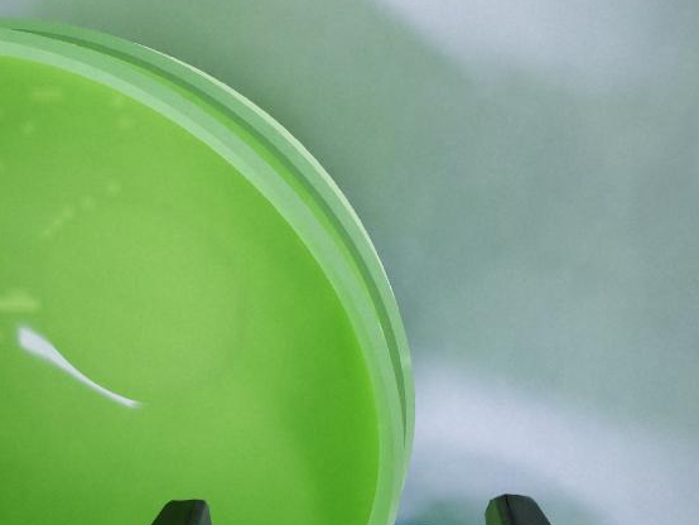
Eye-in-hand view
How much deeper does the point at x=266, y=432 sit in the image than the point at x=39, y=41 (millimetres)? Tell me briefly.
=> Around 61 mm deeper.
I'd like the distance from the camera to the point at x=481, y=337. I need it in millimetres. Tell me briefly.
=> Close to 177 mm.
Of the point at x=525, y=88 and the point at x=52, y=46, which lies nearer to the camera? Tell me briefly.
=> Going with the point at x=52, y=46.
Work out how far the point at x=558, y=394 is from the camera's viewpoint. I need it in millimetres. Tell me briefly.
=> It's roughly 179 mm from the lens.
